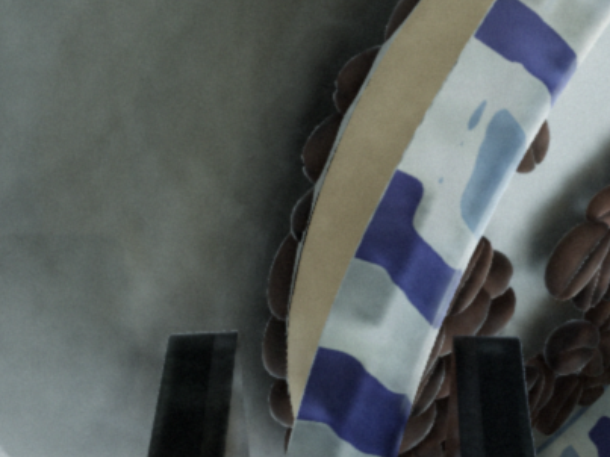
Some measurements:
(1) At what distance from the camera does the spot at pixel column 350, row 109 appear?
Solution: 14.6cm
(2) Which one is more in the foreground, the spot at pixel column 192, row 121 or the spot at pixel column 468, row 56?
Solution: the spot at pixel column 468, row 56
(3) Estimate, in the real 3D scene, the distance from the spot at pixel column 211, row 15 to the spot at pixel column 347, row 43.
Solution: 2.1cm
